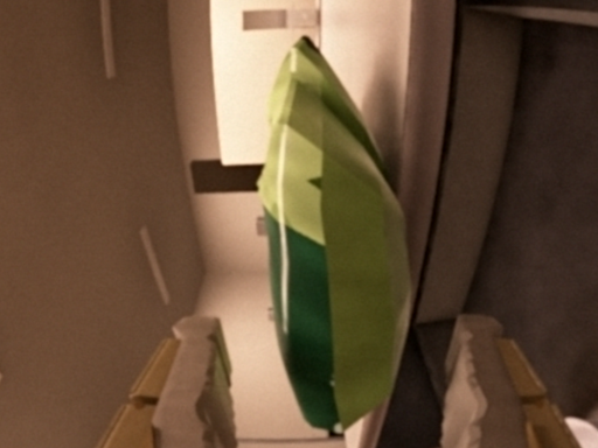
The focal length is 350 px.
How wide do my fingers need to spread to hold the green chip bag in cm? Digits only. 5.4
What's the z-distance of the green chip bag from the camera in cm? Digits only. 10.5
